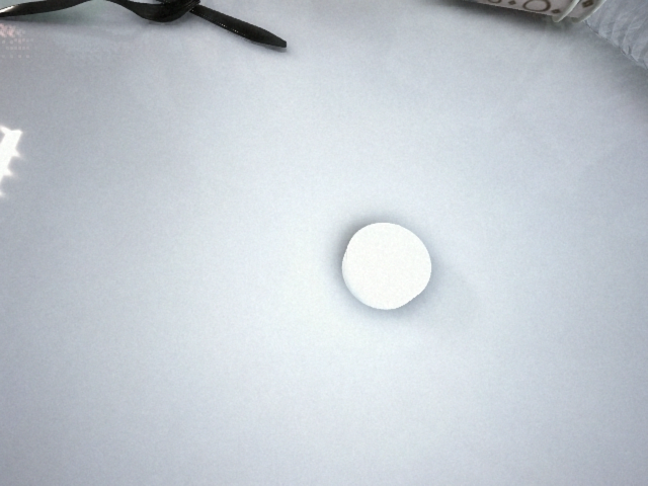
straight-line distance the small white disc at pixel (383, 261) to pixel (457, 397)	0.046 metres
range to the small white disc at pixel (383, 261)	0.077 metres
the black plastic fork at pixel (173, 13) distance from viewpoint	0.163 metres
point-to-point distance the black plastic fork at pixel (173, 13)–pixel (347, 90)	0.141 metres
